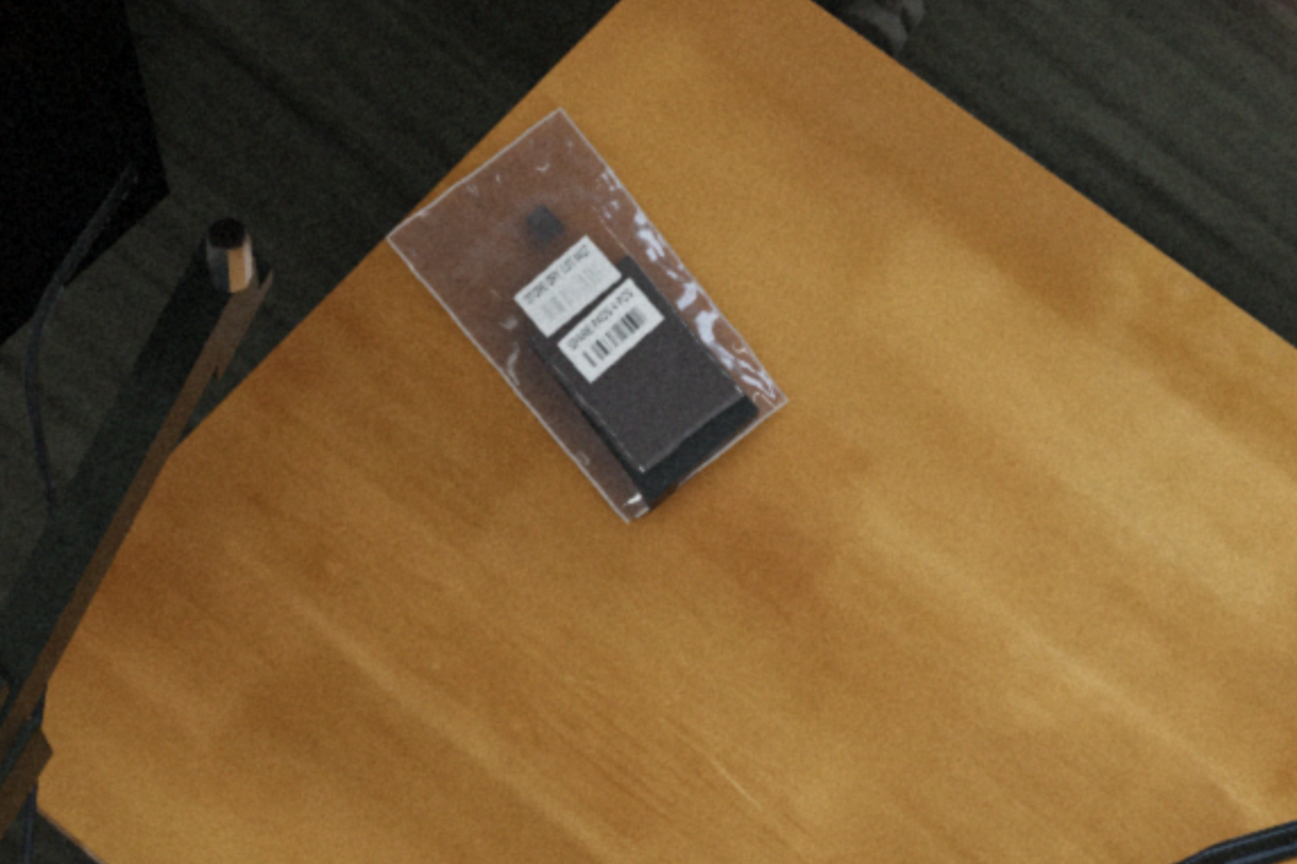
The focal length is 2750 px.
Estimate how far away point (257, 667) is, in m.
1.340
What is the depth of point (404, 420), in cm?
140.1
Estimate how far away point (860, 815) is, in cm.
134.0
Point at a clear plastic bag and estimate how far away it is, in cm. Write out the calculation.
Location: (574, 329)
Opposite edges: (508, 382), (672, 249)
Apparent span = √((672 - 508)² + (382 - 249)²) = 211 px
Physical span ≈ 11.5 cm
Depth = focal length · physical span / apparent span = 2750 · 11.5 / 211 = 149.9 cm
